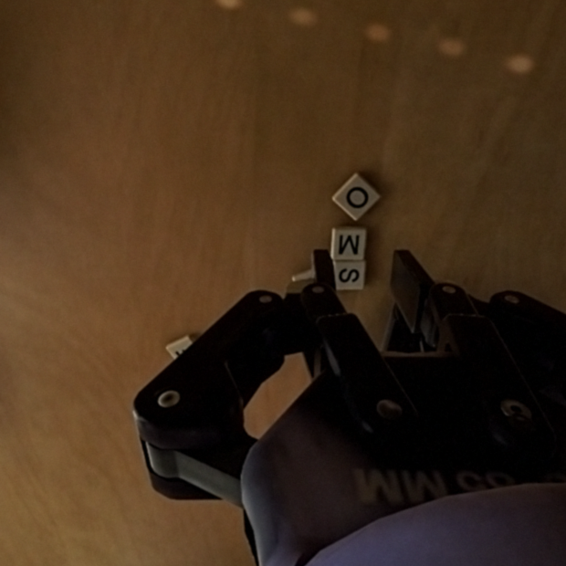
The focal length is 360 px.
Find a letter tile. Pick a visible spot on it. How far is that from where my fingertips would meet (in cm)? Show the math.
Where the fingertips would meet: pixel (360, 267), depth ≈ 17.0 cm
Letter tile: pixel (358, 193), depth ≈ 18.5 cm
Ahead = object depth − fingertip depth = 18.5 − 17.0 = 1.5 cm
Right of the fingertips ≈ 0.3 cm
Down from the fingertips ≈ -3.8 cm
Total distance = √(ahead² + right² + down²) = √(1.5² + 0.3² + (-3.8)²) = 4.1 cm
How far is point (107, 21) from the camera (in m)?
0.159
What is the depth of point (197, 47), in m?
0.163
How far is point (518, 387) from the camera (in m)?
0.076
